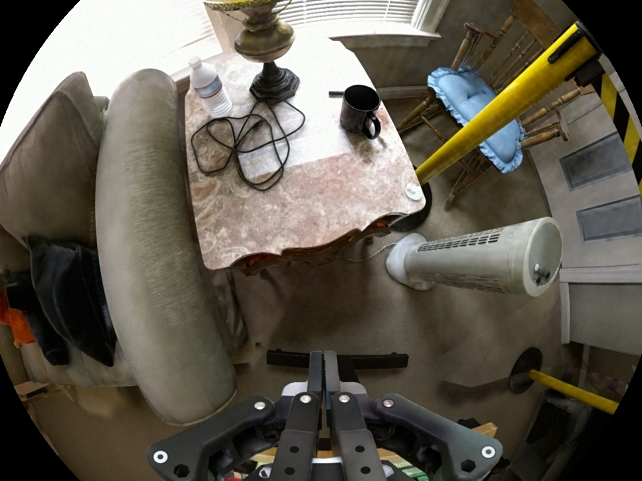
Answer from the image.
[INFO] measured depth of the tower fan at pixel (507, 262): 37.9 centimetres
[INFO] distance from camera to the yellow barricade post at pixel (497, 109): 34.4 centimetres
[INFO] more remote of the wooden chair at pixel (464, 49) and the black mug at pixel (358, 111): the wooden chair
[INFO] d(the wooden chair at pixel (464, 49), the electrical cord at pixel (236, 155)): 89.0 centimetres
[INFO] the tower fan at pixel (507, 262) distance from the yellow barricade post at pixel (497, 109): 32.7 centimetres
[INFO] farther of the electrical cord at pixel (236, 155) and the spot at (533, 134): the spot at (533, 134)
